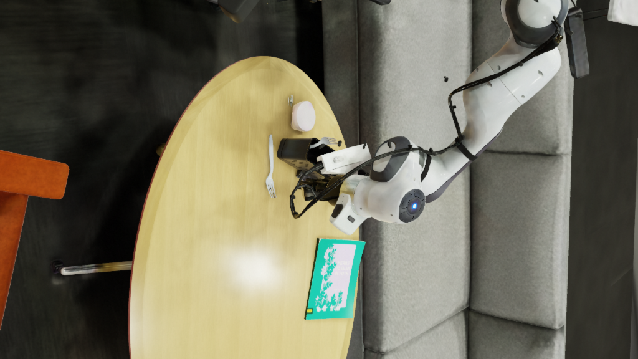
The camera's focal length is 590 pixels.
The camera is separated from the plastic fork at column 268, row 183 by 151 cm.
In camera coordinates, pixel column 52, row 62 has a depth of 163 cm.
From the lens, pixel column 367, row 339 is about 218 cm away.
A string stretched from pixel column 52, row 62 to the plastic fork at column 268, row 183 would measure 71 cm.
